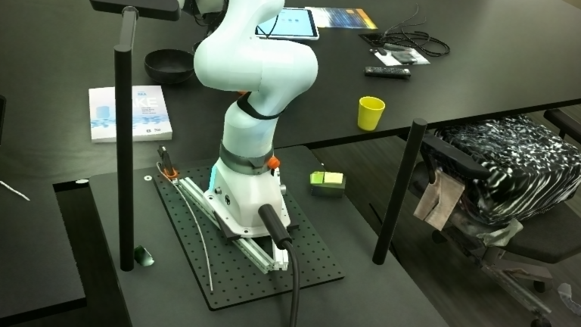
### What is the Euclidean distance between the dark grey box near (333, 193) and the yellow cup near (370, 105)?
approx. 0.46 metres

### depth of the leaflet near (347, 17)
approx. 2.62 metres

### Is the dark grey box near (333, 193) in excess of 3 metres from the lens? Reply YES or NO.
NO

